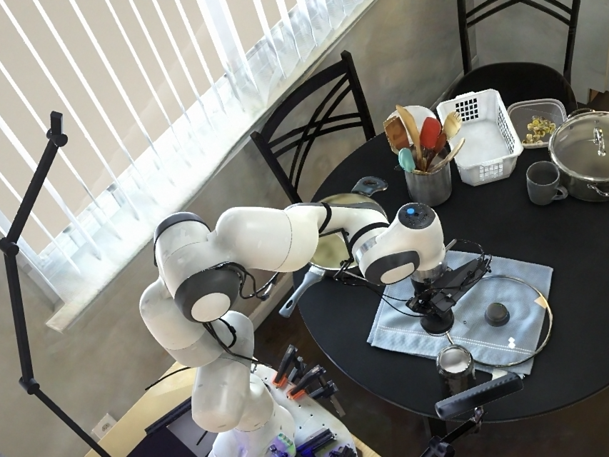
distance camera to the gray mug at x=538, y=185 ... 214 cm
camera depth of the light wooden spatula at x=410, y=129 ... 223 cm
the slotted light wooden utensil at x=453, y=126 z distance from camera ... 218 cm
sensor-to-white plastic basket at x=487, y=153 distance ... 237 cm
